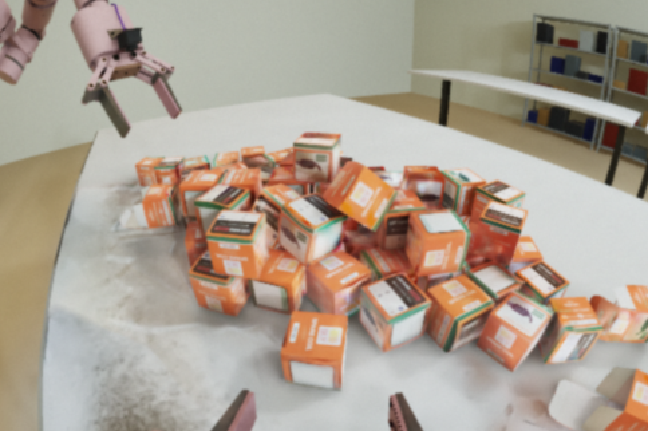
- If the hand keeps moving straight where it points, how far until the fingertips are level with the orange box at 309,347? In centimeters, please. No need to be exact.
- 7cm
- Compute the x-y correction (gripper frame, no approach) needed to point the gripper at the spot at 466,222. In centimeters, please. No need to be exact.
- 18cm to the right, 10cm up
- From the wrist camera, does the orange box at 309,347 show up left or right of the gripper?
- left
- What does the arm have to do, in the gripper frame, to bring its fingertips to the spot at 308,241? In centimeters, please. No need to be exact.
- 2cm to the left, 9cm up, 14cm forward
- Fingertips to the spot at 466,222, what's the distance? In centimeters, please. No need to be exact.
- 32cm
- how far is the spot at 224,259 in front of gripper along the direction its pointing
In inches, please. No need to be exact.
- 5in
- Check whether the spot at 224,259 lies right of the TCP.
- no
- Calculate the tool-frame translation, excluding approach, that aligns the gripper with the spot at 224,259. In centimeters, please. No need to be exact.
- 10cm to the left, 7cm up
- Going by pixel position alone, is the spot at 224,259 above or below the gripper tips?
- above
